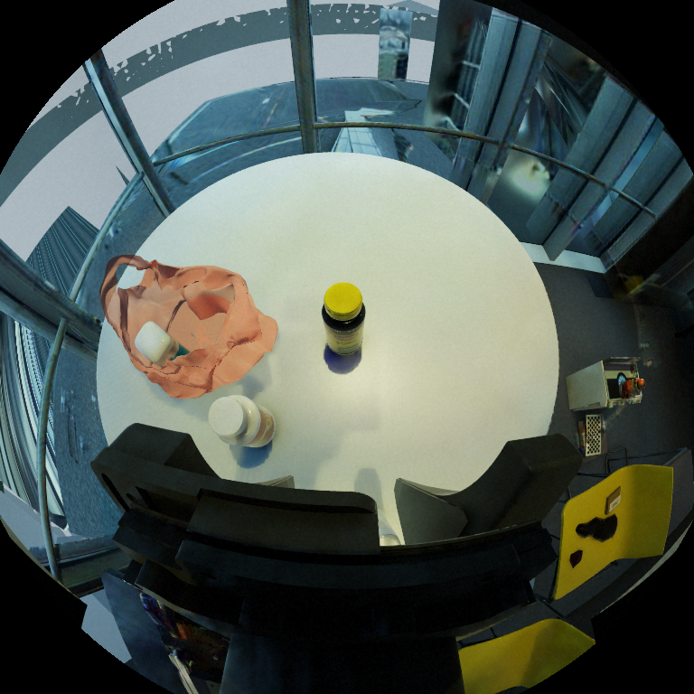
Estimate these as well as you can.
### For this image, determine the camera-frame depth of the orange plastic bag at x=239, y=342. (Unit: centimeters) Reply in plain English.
Relative to the camera, the orange plastic bag at x=239, y=342 sits at a depth of 26.3 cm.

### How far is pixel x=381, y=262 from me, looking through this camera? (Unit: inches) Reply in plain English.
Pixel x=381, y=262 lies at roughly 16.8 in from the camera.

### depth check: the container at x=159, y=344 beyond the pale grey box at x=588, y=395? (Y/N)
N

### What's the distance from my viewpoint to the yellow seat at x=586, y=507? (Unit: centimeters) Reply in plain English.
The yellow seat at x=586, y=507 lies at roughly 51.9 cm from the camera.

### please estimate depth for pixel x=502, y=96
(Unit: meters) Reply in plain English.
The estimated depth of pixel x=502, y=96 from the camera is 0.748 m.

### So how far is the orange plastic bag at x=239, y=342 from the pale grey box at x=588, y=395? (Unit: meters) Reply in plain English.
The real-world distance between the orange plastic bag at x=239, y=342 and the pale grey box at x=588, y=395 is approximately 1.888 m.

